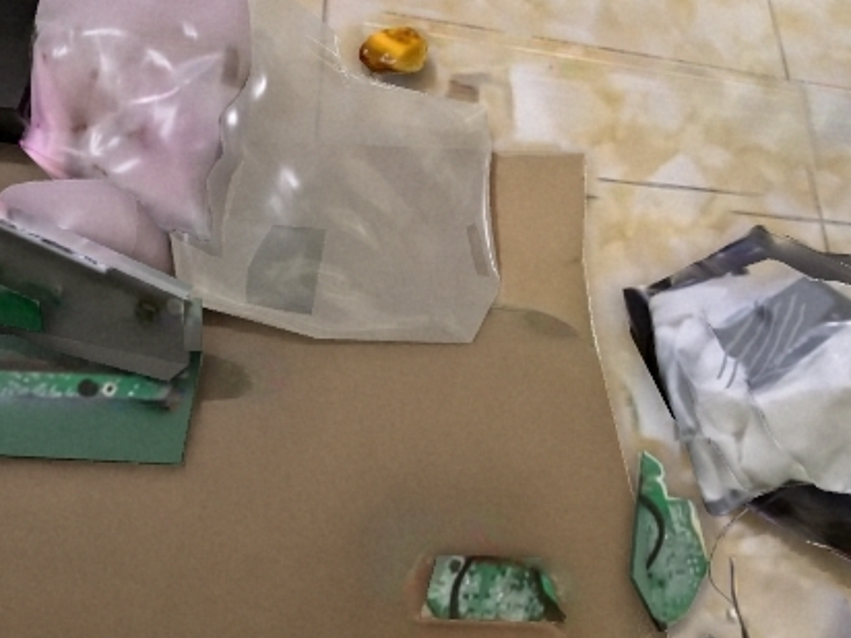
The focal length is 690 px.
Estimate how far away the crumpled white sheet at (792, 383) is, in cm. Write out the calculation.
Actual size: about 17.6 cm
Edges: (780, 262), (803, 484)
Size in pixels = sqrt((803 - 780)^2 + (484 - 262)^2) = 223 px
Depth = focal length * actual size / size in pixels = 690 * 17.6 / 223 = 54.5 cm
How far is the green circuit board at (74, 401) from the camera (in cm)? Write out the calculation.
Actual size: about 7.1 cm
Edges: (69, 460), (78, 357)
Size in pixels = sqrt((78 - 69)^2 + (460 - 357)^2) = 103 px
Depth = focal length * actual size / size in pixels = 690 * 7.1 / 103 = 47.6 cm
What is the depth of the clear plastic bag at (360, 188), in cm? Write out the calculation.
Actual size: about 22.2 cm
Edges: (223, 144), (491, 231)
Size in pixels = sqrt((491 - 223)^2 + (231 - 144)^2) = 282 px
Depth = focal length * actual size / size in pixels = 690 * 22.2 / 282 = 54.3 cm
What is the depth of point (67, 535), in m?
0.448
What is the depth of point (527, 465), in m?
0.526
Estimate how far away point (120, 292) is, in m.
0.453
